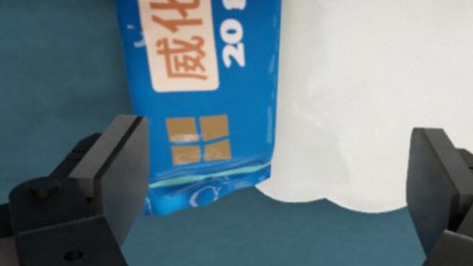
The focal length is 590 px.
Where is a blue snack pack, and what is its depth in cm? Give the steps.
Position in the image: (211, 137)
Edges: (124, 62), (278, 56)
Size in pixels = sqrt((278 - 124)^2 + (62 - 56)^2) = 154 px
Real size ≈ 5.1 cm
Distance = focal length * real size / size in pixels = 590 * 5.1 / 154 = 19.5 cm
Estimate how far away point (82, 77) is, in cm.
24.2
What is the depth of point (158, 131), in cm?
20.4
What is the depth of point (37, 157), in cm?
26.2
